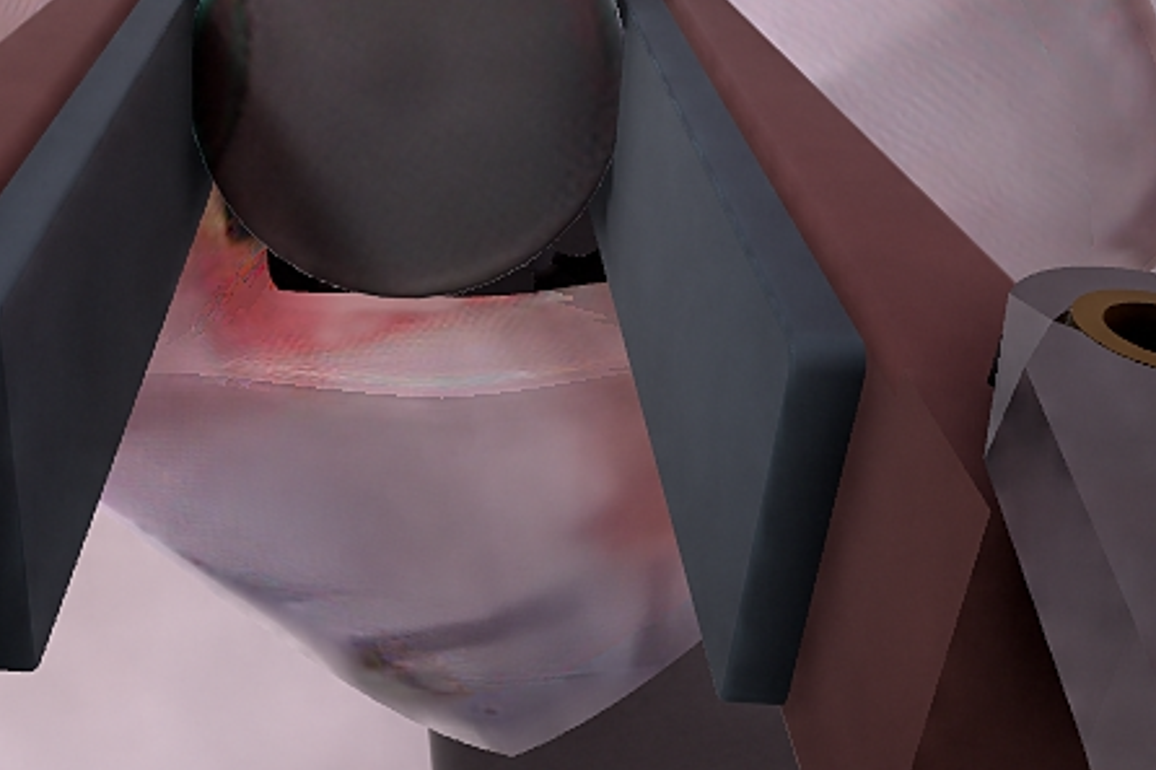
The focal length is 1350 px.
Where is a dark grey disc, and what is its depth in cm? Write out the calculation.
Location: (353, 6)
Opposite edges: (191, 75), (621, 75)
Span in the image = 621 - 191 = 430 px
Real span: about 3.2 cm
Distance from the camera = focal length * real span / span in the image = 1350 * 3.2 / 430 = 10.0 cm
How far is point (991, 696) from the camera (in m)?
0.04
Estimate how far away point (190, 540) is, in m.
0.47
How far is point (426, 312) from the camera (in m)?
0.43
